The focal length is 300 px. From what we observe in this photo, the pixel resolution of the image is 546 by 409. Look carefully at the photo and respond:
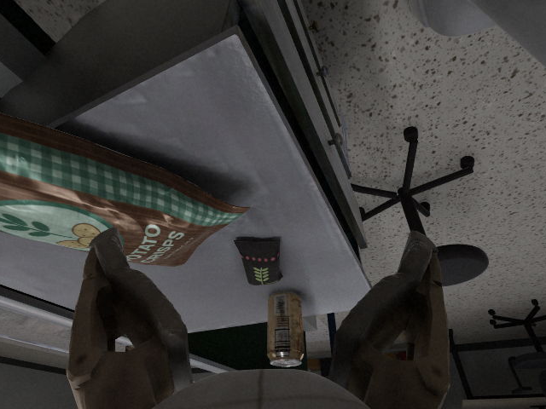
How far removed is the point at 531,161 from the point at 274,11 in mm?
1636

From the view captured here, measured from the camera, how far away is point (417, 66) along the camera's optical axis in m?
1.101

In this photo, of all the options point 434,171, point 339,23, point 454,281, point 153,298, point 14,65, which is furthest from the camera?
point 434,171

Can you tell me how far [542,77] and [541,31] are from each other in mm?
961

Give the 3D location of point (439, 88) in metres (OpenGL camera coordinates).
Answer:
(0.635, 0.444, -1.167)

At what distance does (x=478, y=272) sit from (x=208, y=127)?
1.381m

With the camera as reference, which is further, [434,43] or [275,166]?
[434,43]

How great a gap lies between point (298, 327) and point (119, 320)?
18.27 inches

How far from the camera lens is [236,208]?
1.054 ft

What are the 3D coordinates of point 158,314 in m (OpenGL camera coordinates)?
(-0.038, -0.037, -0.101)

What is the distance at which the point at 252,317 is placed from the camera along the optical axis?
71.1 centimetres

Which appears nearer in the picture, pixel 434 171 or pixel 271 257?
pixel 271 257

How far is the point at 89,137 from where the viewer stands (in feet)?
0.960

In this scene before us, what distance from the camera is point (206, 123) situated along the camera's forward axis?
0.280m

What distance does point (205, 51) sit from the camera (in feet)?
0.749

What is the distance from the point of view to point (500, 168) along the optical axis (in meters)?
1.504

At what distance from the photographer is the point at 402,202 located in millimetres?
1447

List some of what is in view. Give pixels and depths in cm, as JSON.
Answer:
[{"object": "small snack packet", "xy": [259, 264], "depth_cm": 46.4}, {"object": "gold can", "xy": [284, 345], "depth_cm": 51.5}]
